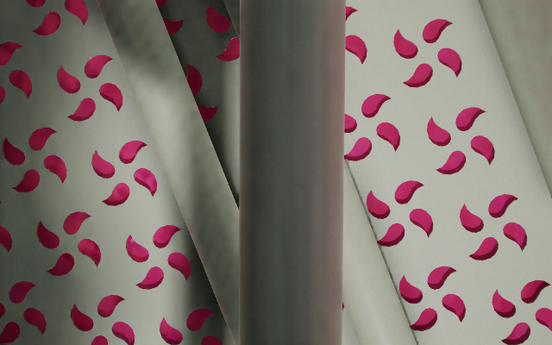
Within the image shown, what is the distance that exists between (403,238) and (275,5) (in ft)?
0.414

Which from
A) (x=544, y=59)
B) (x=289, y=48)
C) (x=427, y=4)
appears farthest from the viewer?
(x=427, y=4)

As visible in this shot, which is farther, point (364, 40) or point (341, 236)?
point (364, 40)

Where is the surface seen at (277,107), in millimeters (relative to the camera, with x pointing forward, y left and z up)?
(87, 0, 10)

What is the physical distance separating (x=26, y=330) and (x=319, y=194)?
15.7 centimetres

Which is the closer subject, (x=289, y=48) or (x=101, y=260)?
(x=289, y=48)

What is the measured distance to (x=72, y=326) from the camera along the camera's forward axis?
20.1 centimetres

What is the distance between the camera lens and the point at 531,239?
19.3 centimetres

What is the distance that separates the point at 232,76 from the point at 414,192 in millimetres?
73

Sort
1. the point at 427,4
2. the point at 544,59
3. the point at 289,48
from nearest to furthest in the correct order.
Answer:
the point at 289,48, the point at 544,59, the point at 427,4

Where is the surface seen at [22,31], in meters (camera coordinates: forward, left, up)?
(0.196, 0.087, 0.048)

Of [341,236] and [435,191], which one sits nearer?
[341,236]

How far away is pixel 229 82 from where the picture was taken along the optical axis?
194mm

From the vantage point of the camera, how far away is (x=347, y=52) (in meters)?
0.192

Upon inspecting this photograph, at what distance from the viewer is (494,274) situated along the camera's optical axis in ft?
0.638

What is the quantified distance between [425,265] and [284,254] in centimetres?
12.0

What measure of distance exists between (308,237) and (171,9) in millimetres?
130

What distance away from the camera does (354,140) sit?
7.62 inches

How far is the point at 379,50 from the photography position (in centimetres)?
19.2

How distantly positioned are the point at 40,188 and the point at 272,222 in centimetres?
13.7

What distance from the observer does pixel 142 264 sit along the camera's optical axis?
199 millimetres

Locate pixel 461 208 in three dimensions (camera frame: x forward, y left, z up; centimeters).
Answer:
(19.4, -6.3, -1.2)

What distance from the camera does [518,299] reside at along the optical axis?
7.66 inches
